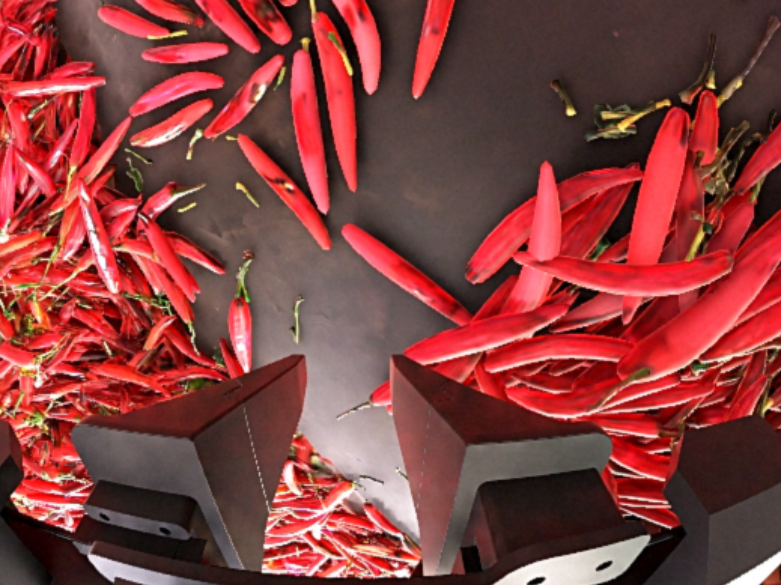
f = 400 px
tool tip to the loose chili @ (432, 30), distance please
[millimetres] Say it as you would aloud. One hundred seventy millimetres
displacement to pixel (485, 89), fingertip origin, gripper axes
[millimetres] Say it as you would aloud. Right: seventy millimetres, up: one hundred two millimetres and forward: one hundred seven millimetres
Tell the distance of the fingers tips to pixel (38, 191). [millimetres] Say it as you would aloud. Four hundred millimetres
